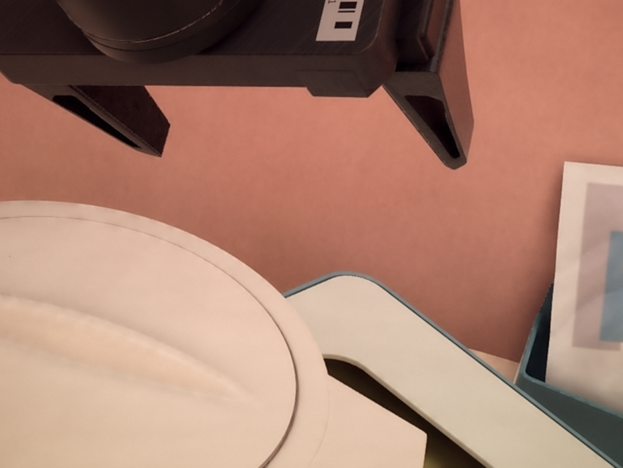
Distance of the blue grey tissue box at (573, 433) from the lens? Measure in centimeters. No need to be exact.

About 44 centimeters.

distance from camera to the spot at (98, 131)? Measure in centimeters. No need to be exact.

About 65 centimeters.

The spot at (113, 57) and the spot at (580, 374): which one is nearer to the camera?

The spot at (113, 57).

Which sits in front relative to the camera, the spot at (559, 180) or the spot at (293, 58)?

The spot at (293, 58).

